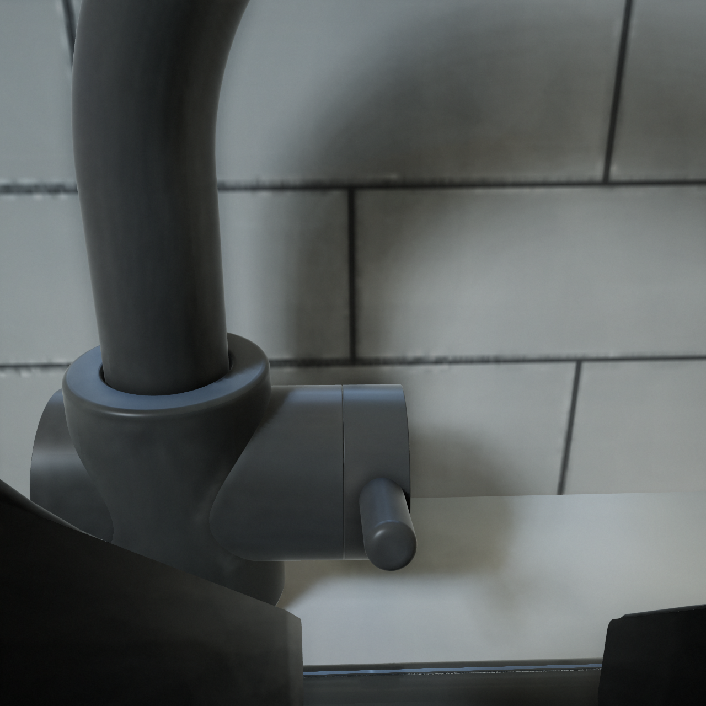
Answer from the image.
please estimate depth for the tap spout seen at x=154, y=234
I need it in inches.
4 inches
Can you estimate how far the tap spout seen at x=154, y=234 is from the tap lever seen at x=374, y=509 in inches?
2 inches
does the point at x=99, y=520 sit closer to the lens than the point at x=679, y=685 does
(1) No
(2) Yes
1
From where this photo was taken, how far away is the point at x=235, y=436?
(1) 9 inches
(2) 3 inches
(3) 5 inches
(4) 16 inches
3
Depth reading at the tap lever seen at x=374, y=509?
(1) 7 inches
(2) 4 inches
2
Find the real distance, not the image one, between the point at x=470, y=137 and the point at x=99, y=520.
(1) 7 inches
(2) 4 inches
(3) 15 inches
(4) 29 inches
2
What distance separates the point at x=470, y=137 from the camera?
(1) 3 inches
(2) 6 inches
2
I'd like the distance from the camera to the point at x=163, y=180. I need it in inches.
4 inches
